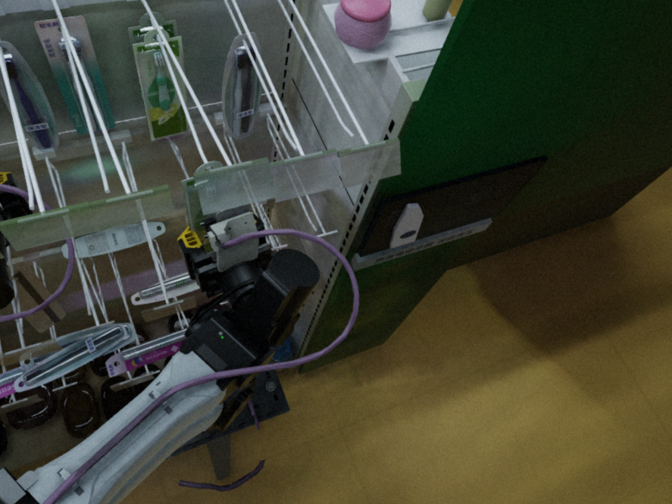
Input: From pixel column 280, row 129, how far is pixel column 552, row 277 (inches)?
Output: The direct distance between pixel column 280, row 129 and pixel column 552, row 277 works out to 63.1 in.
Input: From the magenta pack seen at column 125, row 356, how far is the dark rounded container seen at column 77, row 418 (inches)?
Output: The direct distance between the magenta pack seen at column 125, row 356 and the dark rounded container seen at column 77, row 418 works out to 25.2 in.
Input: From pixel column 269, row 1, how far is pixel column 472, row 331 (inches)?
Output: The direct distance between pixel column 269, row 1 and pixel column 472, row 331 works out to 61.9 in.
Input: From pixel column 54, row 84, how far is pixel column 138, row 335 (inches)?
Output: The direct distance between pixel column 54, row 84 and pixel column 138, row 335 works out to 40.9 in.
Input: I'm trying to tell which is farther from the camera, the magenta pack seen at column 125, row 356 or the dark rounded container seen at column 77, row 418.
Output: Looking at the magenta pack seen at column 125, row 356 and the dark rounded container seen at column 77, row 418, the one further back is the dark rounded container.
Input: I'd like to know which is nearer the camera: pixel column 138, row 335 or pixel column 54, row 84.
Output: In the depth comparison of pixel column 138, row 335 and pixel column 54, row 84, the closer one is pixel column 54, row 84.
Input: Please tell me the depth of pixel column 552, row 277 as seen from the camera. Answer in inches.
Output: Seen from the camera, pixel column 552, row 277 lies at a depth of 88.5 in.
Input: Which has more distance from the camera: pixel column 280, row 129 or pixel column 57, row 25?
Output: As for pixel column 57, row 25 and pixel column 280, row 129, the farther away is pixel column 280, row 129.
